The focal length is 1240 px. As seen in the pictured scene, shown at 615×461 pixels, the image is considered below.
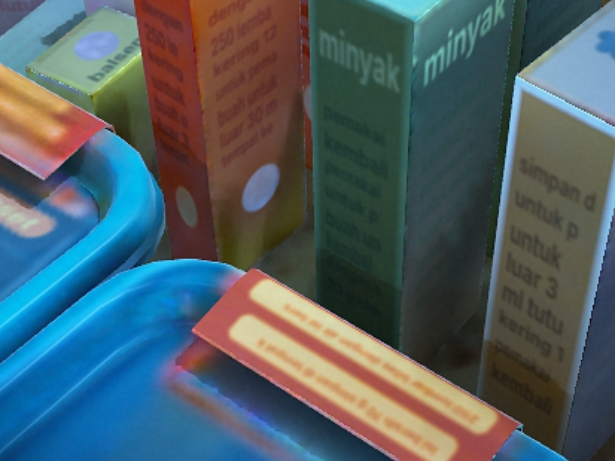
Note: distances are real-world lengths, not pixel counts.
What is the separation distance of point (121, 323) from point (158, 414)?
0.074 ft

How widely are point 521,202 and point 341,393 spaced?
53mm

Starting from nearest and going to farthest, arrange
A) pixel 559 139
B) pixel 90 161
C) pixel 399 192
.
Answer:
pixel 559 139
pixel 399 192
pixel 90 161

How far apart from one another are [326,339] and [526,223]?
4.7 centimetres

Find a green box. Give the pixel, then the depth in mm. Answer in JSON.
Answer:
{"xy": [390, 54], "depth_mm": 252}

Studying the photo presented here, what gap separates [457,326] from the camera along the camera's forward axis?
0.34 m

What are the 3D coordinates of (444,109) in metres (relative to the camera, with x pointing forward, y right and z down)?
(0.271, 0.030, -0.027)

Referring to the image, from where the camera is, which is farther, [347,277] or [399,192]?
[347,277]

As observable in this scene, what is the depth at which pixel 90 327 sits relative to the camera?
25.9cm

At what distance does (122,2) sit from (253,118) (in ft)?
0.23

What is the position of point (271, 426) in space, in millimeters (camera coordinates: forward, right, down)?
(252, -7, 40)

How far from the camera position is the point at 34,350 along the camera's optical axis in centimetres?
25.3

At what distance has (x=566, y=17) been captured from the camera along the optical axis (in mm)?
320

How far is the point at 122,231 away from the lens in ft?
0.90

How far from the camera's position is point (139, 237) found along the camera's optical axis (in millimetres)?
281

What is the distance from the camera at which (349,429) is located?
0.785 ft

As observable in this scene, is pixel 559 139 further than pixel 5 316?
No

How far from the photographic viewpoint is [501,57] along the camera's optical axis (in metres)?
0.28
